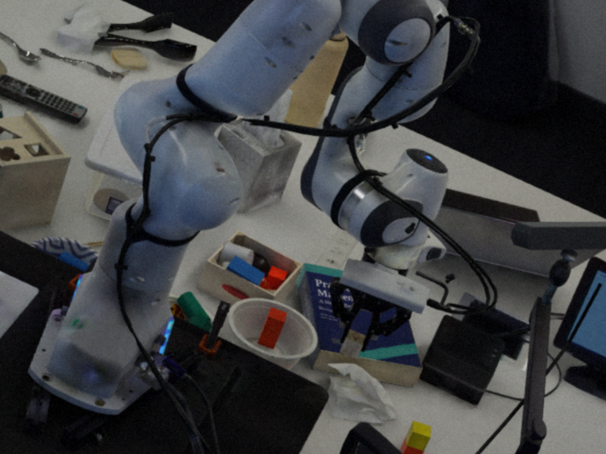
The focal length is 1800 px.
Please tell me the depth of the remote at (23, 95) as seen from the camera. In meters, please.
That's 3.36 m.

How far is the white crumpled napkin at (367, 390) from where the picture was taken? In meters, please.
Estimated at 2.91 m.

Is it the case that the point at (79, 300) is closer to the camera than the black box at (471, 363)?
Yes

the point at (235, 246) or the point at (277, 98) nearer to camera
The point at (277, 98), I think.

